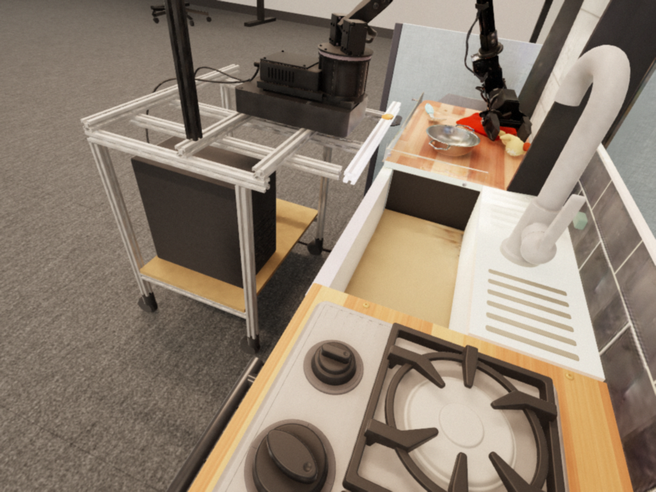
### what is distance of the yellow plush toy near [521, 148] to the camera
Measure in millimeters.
Maybe 662 millimetres.

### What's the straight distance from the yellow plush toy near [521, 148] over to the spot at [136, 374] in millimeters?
936 millimetres or so.

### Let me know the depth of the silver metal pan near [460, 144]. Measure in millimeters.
It's roughly 682 millimetres from the lens.

